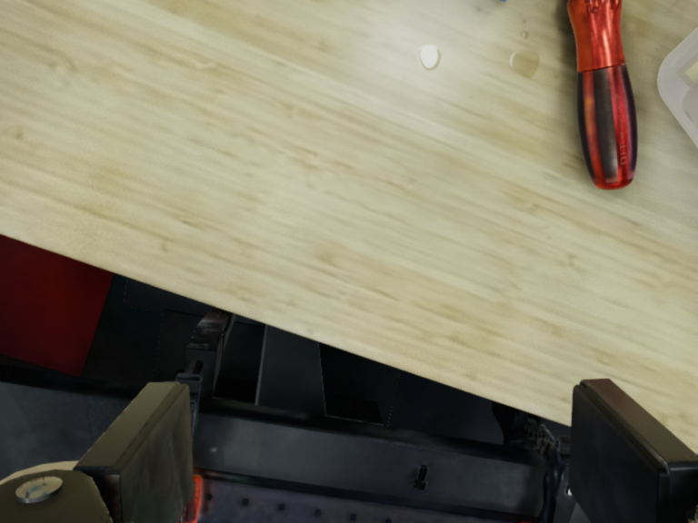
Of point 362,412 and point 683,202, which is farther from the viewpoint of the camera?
point 362,412

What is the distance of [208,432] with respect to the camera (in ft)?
1.47

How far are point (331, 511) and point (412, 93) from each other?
0.29 metres

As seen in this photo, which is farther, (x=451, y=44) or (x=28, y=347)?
(x=28, y=347)

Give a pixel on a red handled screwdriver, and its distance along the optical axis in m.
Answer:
(600, 150), 0.374 m

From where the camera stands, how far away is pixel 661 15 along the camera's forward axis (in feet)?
1.26

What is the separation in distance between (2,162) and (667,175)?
0.40m

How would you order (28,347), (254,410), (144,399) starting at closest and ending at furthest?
(144,399) < (254,410) < (28,347)

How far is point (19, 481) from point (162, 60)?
0.33m

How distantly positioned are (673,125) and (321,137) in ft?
0.71

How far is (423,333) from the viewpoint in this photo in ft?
1.38

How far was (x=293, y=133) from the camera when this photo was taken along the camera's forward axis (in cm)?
38.3

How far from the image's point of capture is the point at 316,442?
456 millimetres

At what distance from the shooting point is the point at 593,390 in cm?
11.3

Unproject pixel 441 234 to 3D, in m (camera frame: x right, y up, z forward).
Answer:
(0.057, 0.017, 0.406)

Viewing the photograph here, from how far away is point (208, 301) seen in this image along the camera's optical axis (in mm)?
404

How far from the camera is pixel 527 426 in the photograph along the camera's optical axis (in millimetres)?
507

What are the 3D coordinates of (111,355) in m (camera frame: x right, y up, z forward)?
(-0.447, -0.177, 1.227)
